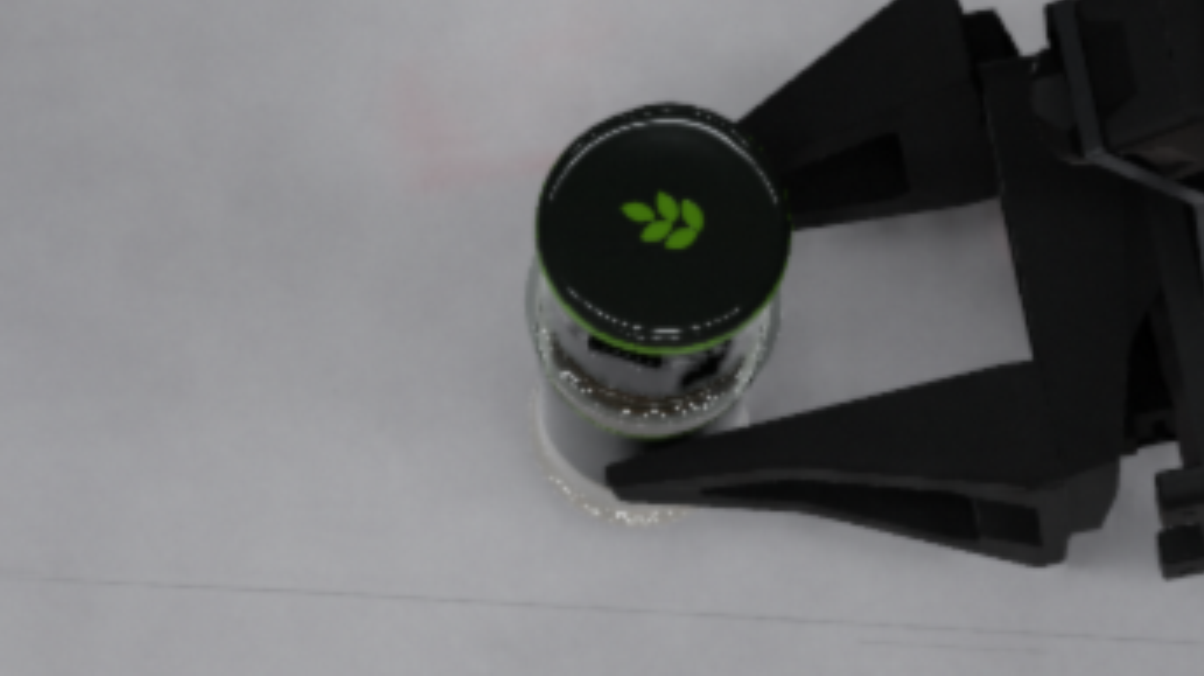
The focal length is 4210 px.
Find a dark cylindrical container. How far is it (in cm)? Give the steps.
Pixel: (652, 190)
Opposite edges: (525, 301), (779, 330)
Size in pixels = √((779 − 525)² + (330 − 301)²) = 256 px
True size ≈ 4.2 cm
Distance = focal length × true size / size in pixels = 4210 × 4.2 / 256 = 69.1 cm
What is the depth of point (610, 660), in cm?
76.9
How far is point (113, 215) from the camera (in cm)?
79.6
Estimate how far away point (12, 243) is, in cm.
79.5
